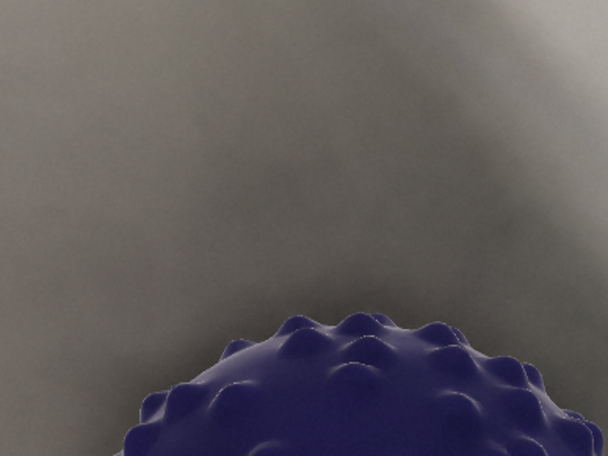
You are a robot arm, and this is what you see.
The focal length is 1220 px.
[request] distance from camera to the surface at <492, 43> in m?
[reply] 0.194 m
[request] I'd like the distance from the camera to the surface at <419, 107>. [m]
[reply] 0.197 m
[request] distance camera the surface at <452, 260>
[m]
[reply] 0.205 m
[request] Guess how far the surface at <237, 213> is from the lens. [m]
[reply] 0.203 m
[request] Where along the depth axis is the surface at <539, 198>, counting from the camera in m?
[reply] 0.202 m
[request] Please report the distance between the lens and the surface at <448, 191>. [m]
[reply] 0.202 m
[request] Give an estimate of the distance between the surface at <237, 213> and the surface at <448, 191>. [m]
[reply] 0.035 m
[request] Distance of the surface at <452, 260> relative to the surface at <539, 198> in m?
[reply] 0.018 m
